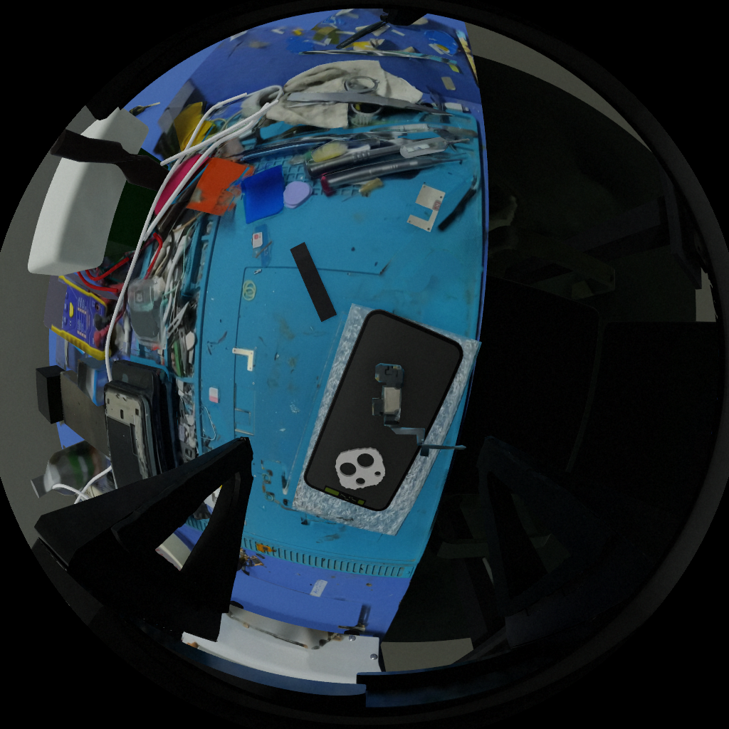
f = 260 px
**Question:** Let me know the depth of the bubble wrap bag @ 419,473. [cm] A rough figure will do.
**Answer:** I'd estimate 19 cm.

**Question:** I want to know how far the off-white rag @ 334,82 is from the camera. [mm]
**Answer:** Maybe 128 mm.

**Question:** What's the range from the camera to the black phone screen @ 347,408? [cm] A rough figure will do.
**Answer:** The camera is 18 cm from the black phone screen @ 347,408.

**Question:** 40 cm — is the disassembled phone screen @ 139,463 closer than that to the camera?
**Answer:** yes

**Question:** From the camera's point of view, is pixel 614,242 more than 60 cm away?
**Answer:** no

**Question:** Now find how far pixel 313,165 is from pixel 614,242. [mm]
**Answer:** Best guess: 528 mm.

